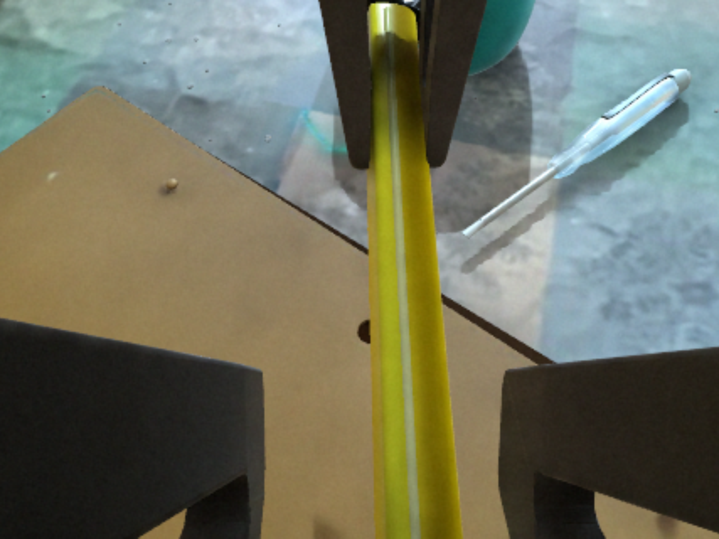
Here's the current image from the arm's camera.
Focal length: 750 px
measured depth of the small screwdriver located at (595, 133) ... 10.8 in
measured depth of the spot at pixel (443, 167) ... 11.1 in
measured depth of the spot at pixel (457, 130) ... 11.5 in
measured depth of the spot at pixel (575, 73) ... 12.3 in
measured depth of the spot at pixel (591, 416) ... 2.2 in
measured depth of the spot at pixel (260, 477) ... 3.2 in
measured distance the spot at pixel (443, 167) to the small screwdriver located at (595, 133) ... 2.2 in
